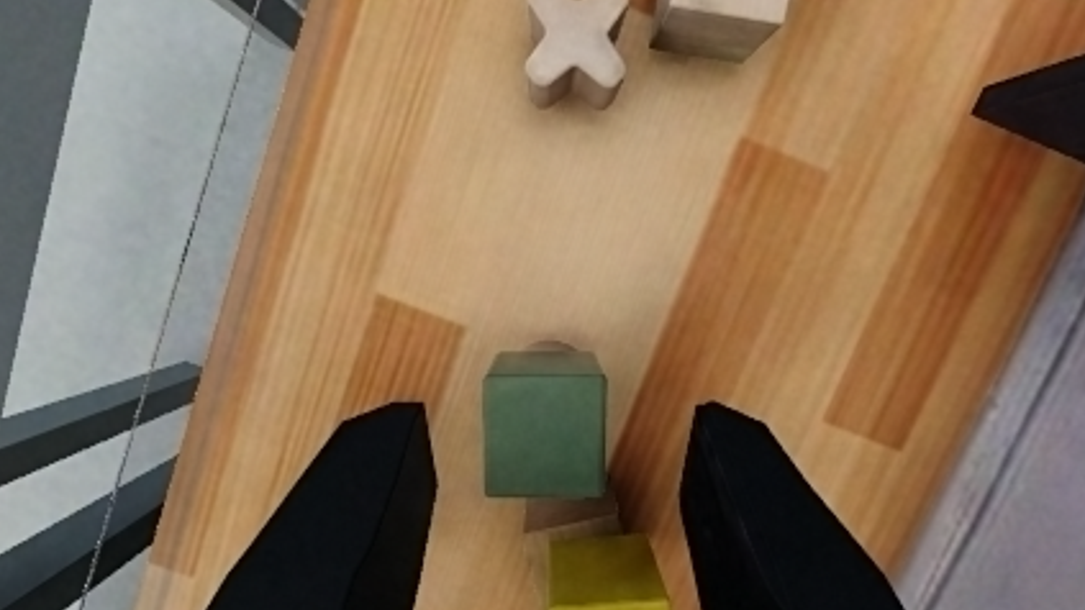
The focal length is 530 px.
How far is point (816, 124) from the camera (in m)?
0.159
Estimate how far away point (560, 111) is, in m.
0.159
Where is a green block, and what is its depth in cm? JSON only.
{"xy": [532, 395], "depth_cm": 11.3}
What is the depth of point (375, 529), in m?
0.064
